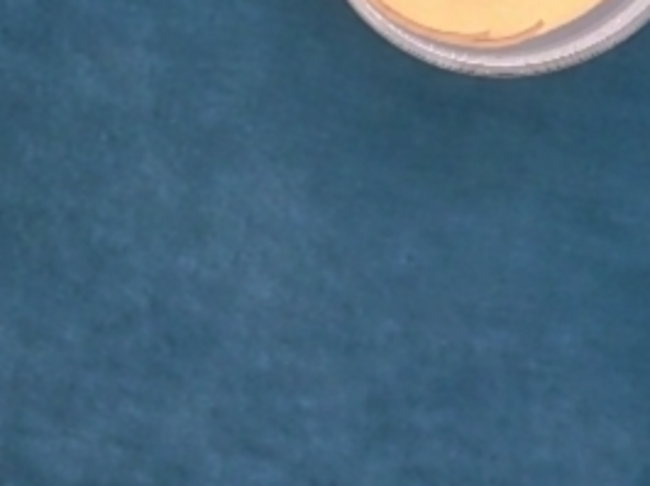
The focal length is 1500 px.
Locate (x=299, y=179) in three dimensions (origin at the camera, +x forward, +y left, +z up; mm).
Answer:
(389, 7, 16)

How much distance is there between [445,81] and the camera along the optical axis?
38.5 cm

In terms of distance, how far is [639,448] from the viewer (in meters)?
0.418

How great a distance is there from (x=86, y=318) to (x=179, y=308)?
2.5cm

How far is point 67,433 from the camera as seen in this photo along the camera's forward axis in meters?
0.405

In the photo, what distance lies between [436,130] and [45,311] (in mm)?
113

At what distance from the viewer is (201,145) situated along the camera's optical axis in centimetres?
38.5

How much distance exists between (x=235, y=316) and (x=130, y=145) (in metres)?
0.054

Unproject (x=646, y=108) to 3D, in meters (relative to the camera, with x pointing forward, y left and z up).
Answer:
(0.390, -0.082, 0.034)

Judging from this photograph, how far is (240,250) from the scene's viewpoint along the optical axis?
0.394 m

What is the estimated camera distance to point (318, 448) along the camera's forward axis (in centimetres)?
41.2

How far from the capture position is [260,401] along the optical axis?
0.406 meters

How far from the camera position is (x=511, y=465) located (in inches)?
16.41

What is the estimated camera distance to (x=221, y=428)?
1.339ft

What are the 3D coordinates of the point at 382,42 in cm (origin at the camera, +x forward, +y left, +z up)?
(38.1, -1.4, 5.0)
